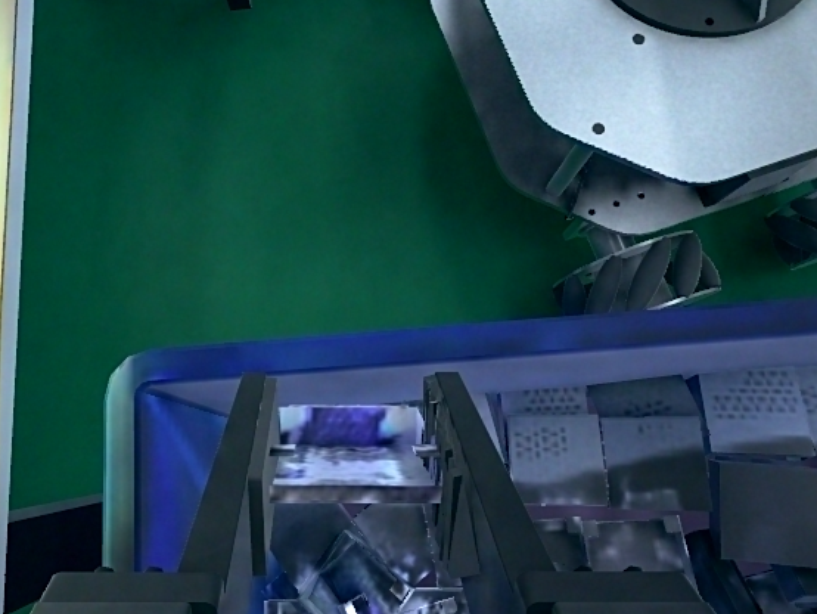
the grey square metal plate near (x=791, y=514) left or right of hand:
right
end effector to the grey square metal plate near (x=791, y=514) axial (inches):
3
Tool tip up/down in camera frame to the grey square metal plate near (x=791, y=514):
down
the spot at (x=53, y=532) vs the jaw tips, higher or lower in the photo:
lower
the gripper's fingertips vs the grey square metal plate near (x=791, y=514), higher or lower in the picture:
higher
